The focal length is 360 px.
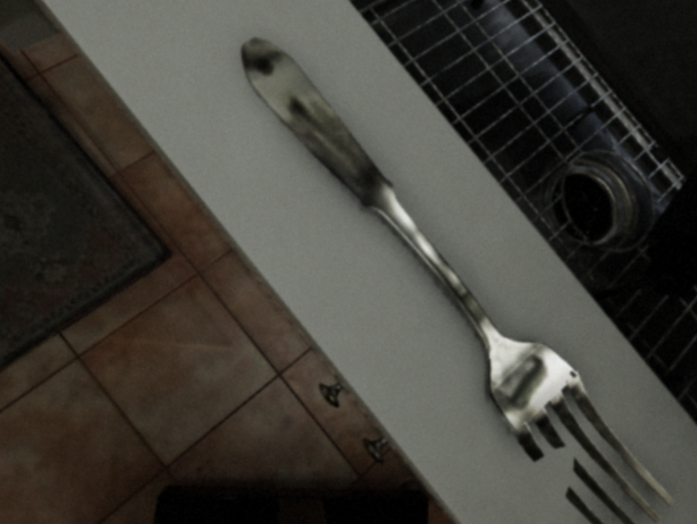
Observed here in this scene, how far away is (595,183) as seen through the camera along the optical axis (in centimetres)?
45.7

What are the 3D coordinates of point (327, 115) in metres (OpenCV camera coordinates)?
(-0.007, -0.048, 0.123)

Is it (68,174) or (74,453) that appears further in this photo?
(68,174)

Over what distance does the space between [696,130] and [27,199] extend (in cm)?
133.3

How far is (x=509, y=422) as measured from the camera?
0.111 meters

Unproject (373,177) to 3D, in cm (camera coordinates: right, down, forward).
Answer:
(0.8, -2.7, 11.8)

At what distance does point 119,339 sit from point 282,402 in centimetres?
43.8

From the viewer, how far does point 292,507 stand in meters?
0.766

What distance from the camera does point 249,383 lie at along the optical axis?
950mm

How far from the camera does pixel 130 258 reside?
0.966 metres

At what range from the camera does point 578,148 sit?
0.411 metres

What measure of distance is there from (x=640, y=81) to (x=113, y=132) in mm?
1166

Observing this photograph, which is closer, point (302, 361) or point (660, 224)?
point (660, 224)

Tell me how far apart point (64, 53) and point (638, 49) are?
1330mm

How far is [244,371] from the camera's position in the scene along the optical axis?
954mm

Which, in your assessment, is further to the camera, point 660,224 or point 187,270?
point 187,270

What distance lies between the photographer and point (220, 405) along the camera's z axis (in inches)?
36.57
